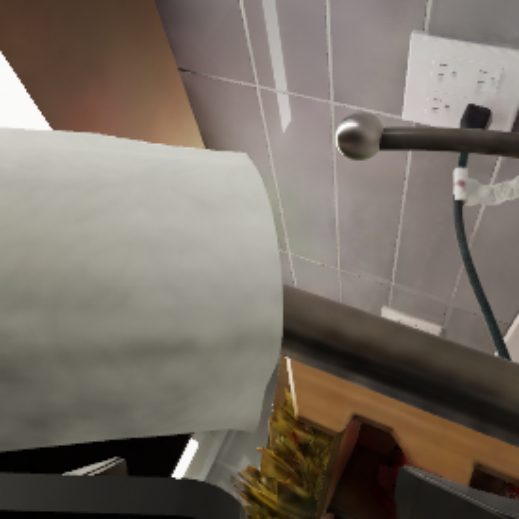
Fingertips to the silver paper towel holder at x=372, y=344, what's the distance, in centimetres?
5.6
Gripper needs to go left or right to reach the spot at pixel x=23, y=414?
left
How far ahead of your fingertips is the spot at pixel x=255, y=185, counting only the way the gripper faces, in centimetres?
7.0
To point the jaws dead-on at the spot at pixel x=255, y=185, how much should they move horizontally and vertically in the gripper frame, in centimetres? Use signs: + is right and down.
-0.3, -5.8
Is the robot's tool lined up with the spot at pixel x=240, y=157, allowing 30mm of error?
no
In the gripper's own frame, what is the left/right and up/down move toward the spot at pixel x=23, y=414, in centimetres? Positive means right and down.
-6.8, -1.1
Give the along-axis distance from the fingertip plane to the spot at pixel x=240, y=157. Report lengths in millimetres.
101
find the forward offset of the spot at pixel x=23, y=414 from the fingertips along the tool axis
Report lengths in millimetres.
10
